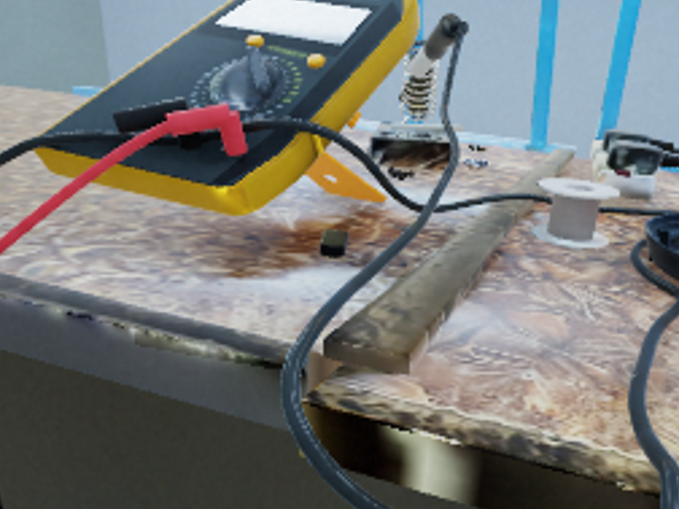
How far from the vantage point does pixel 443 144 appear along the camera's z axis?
615 millimetres

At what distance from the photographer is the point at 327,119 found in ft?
1.09

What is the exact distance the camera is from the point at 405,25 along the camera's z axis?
374 mm

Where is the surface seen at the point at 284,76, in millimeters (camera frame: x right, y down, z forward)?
(-28, -98, 347)

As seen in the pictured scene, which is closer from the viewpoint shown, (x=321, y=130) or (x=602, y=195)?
(x=321, y=130)

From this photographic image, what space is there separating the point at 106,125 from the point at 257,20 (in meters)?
0.12

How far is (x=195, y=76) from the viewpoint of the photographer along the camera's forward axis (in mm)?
369

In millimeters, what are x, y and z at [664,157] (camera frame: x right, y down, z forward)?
(289, -87, 499)

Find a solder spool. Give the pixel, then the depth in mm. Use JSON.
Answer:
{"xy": [575, 211], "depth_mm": 381}

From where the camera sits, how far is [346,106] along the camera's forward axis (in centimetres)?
34.3

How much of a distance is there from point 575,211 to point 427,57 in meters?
0.27

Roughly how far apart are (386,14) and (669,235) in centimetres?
23.2

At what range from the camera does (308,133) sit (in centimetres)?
32.1

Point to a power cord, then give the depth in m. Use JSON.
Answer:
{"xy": [308, 335], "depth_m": 0.212}

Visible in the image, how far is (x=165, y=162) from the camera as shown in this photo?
0.32 m

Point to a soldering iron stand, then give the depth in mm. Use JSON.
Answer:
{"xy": [432, 152], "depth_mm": 619}

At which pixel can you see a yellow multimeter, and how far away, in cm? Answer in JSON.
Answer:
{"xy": [281, 52], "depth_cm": 37.1}

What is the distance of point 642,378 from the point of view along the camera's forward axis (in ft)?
0.65

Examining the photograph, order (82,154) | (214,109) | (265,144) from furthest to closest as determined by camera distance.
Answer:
1. (82,154)
2. (265,144)
3. (214,109)

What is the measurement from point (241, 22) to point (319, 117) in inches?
4.56

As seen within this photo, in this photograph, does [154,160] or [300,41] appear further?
[300,41]
